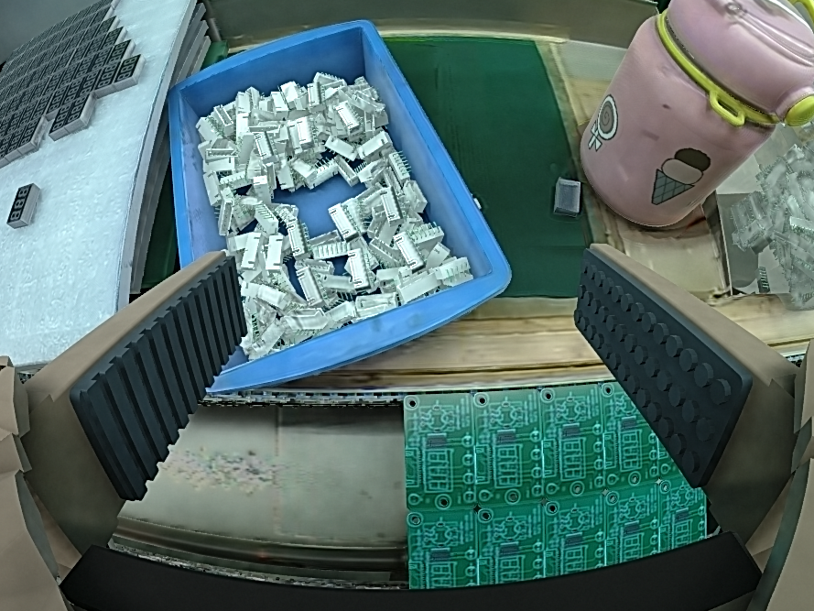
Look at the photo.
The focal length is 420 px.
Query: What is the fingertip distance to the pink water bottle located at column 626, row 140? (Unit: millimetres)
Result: 163 millimeters
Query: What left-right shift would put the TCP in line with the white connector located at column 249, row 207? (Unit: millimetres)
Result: Left: 90 millimeters
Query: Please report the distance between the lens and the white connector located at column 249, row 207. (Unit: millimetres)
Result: 224 millimeters
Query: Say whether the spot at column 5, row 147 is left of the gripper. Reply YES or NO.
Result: YES
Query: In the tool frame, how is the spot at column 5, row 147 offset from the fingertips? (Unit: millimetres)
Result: Left: 267 millimeters, then up: 60 millimeters, then forward: 104 millimeters
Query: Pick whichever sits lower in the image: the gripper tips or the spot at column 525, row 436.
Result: The spot at column 525, row 436
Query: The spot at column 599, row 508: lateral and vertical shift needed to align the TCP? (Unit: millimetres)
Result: Right: 104 millimeters, then down: 151 millimeters
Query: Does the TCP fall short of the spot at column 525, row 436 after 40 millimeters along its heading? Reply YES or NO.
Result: YES
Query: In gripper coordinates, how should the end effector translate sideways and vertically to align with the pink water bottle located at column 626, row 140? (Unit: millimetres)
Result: Right: 115 millimeters, then up: 36 millimeters
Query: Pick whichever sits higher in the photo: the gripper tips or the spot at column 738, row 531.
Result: The gripper tips
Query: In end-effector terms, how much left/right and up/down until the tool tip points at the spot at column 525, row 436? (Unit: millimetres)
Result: Right: 61 millimeters, then down: 116 millimeters
